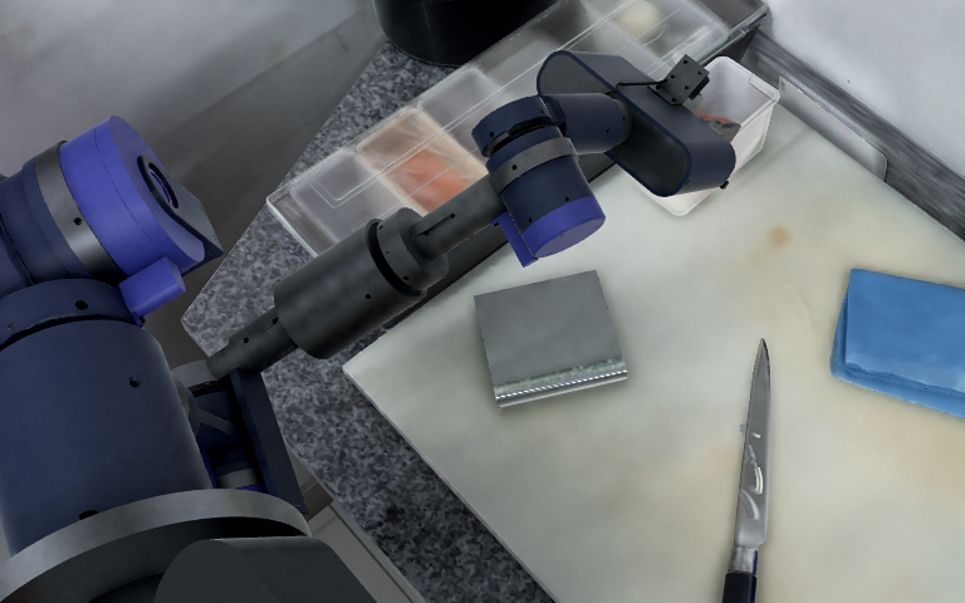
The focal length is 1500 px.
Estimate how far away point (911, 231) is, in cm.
138.0
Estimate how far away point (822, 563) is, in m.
1.21
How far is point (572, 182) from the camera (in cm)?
105.3
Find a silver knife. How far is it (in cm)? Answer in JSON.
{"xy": [758, 420], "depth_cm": 128.6}
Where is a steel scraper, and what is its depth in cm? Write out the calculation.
Position in the image: (571, 349)
Edges: (486, 352), (612, 324)
Size in the image = sqrt((612 - 486)**2 + (352 - 324)**2) = 129 px
Real size ~ 11.5 cm
Distance = focal length * real size / size in the image = 1500 * 11.5 / 129 = 133.7 cm
